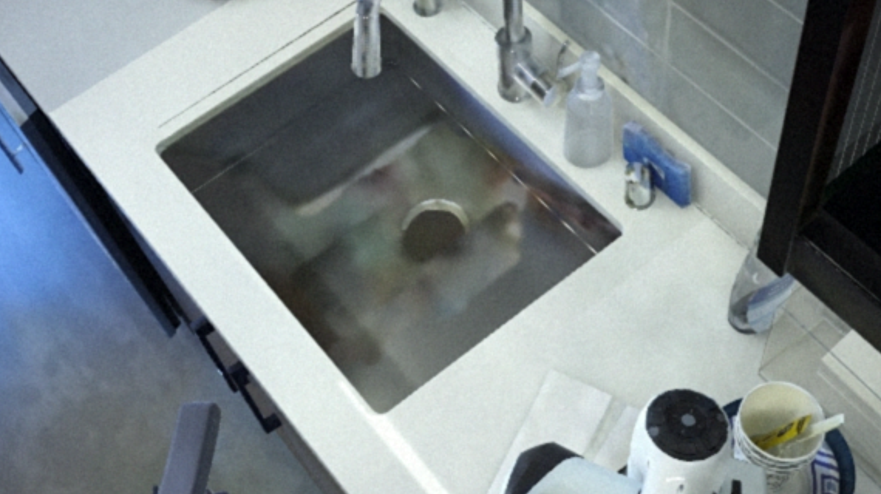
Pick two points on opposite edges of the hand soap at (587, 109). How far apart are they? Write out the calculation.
True size ≈ 5.9 cm
Opposite edges: (565, 110), (611, 108)
Apparent size = √((611 − 565)² + (110 − 108)²) = 46 px
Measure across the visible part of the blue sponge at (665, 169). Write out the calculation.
True size ≈ 12.0 cm
Opposite edges: (623, 132), (690, 192)
Apparent size = √((690 − 623)² + (192 − 132)²) = 90 px
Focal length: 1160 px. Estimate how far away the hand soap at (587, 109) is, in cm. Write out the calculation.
Distance from the camera = focal length × true size / apparent size = 1160 × 5.9 / 46 = 148.8 cm
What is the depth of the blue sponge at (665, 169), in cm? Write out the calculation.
Distance from the camera = focal length × true size / apparent size = 1160 × 12.0 / 90 = 154.7 cm
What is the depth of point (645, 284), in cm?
148.0
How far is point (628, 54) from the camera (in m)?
1.467
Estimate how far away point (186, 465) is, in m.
1.084
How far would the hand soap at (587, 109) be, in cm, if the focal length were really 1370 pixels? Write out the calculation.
Distance from the camera = focal length × true size / apparent size = 1370 × 5.9 / 46 = 175.7 cm
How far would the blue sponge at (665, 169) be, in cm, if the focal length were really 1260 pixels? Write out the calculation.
Distance from the camera = focal length × true size / apparent size = 1260 × 12.0 / 90 = 168.0 cm
